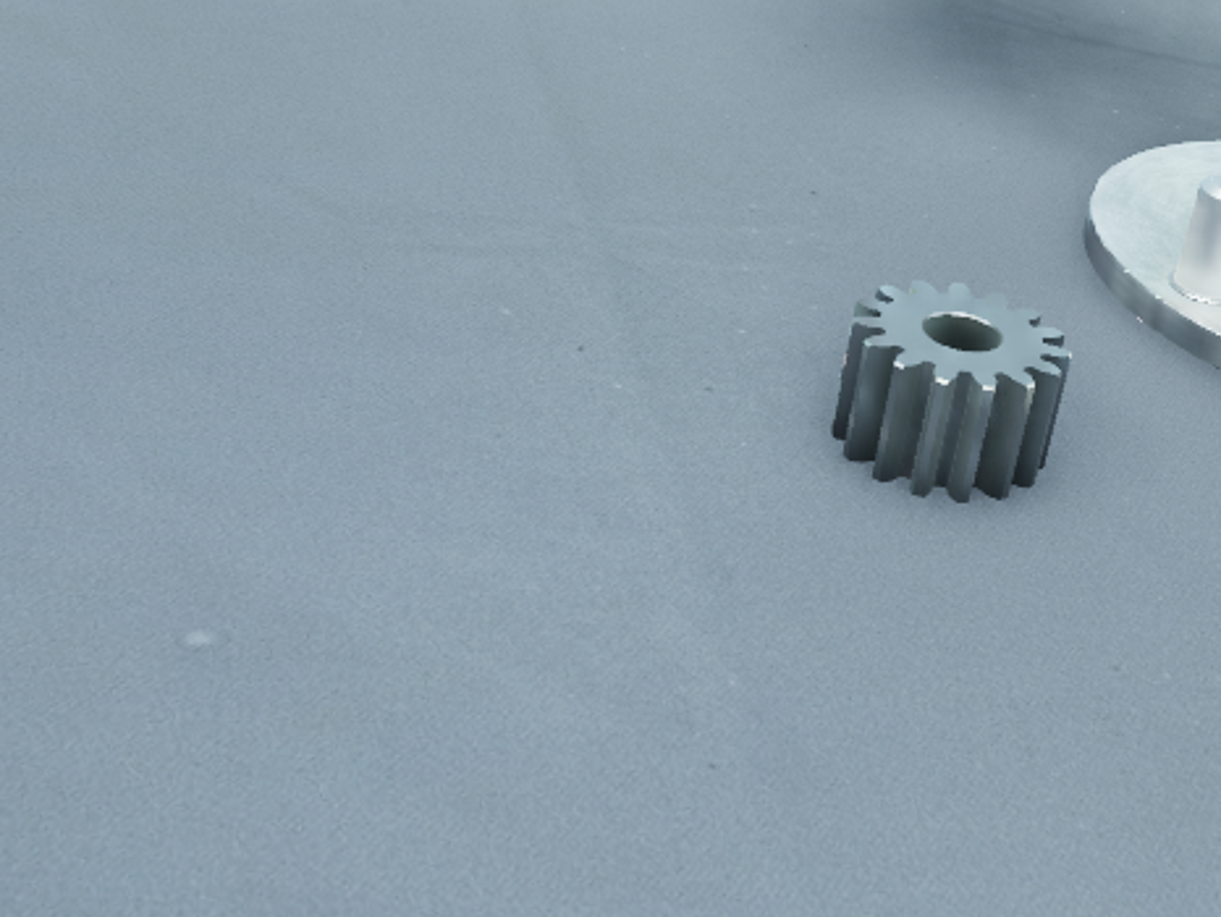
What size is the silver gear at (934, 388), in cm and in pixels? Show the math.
Physical span: about 4.1 cm
Edge pixels: (844, 366), (1055, 419)
Span in pixels = sqrt((1055 - 844)^2 + (419 - 366)^2) = 218 px
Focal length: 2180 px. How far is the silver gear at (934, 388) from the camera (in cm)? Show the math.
Depth = focal length * physical span / span in pixels = 2180 * 4.1 / 218 = 41.0 cm
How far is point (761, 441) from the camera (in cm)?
41.4
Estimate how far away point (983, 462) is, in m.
0.41
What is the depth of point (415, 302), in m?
0.43
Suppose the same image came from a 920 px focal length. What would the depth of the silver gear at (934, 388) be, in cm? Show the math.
Depth = focal length * physical span / span in pixels = 920 * 4.1 / 218 = 17.3 cm
